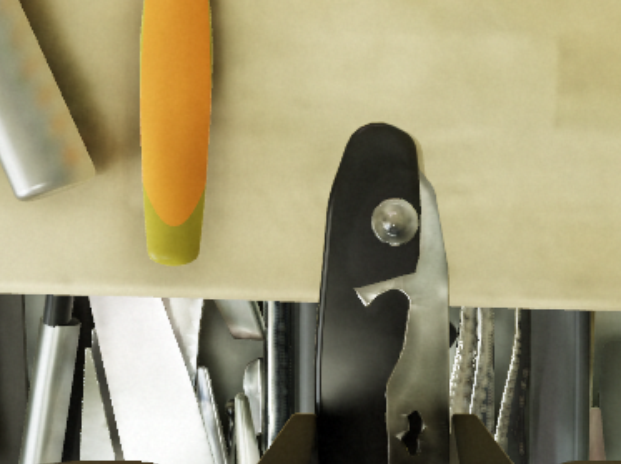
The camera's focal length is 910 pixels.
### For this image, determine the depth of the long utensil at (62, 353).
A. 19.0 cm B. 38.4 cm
B. 38.4 cm

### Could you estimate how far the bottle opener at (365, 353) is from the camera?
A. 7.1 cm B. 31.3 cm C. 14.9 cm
C. 14.9 cm

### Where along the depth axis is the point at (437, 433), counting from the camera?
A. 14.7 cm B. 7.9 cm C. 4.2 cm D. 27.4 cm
A. 14.7 cm

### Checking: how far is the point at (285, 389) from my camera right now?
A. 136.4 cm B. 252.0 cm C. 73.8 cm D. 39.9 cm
D. 39.9 cm

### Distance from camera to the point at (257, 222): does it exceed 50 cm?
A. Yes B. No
B. No

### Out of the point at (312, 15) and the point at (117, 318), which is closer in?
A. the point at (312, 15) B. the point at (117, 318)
A. the point at (312, 15)

